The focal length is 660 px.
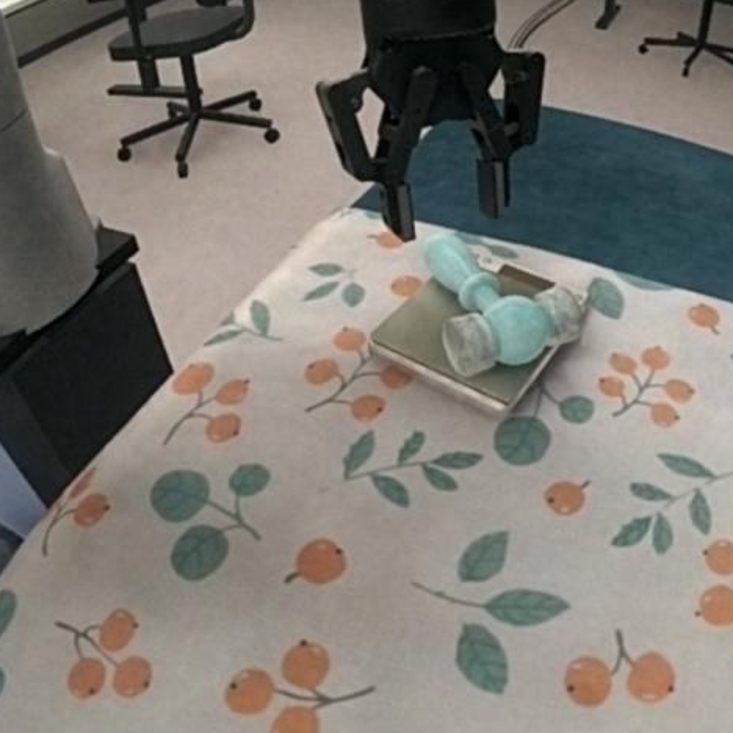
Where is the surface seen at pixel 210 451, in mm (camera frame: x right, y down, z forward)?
(-88, 47, 361)

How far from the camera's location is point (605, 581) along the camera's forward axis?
284 mm

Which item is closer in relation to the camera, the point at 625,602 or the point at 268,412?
the point at 625,602

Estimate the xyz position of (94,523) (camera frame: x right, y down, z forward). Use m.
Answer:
(-0.148, 0.084, 0.330)

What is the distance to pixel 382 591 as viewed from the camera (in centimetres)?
29.3

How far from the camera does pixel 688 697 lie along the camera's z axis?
0.24 metres

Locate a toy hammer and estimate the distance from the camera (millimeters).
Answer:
[519,331], 341 millimeters

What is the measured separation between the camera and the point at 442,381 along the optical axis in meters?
0.37

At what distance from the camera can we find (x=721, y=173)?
0.56 m

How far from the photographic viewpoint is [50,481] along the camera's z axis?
0.56 metres

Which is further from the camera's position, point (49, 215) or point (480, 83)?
point (49, 215)

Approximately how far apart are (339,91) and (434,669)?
11.21 inches

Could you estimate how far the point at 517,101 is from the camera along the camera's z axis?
36.9 cm

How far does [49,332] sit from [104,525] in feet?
0.63

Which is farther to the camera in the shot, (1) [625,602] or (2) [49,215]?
(2) [49,215]

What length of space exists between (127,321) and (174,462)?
0.21m

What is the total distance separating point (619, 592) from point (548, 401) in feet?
0.41

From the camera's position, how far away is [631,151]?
593 mm
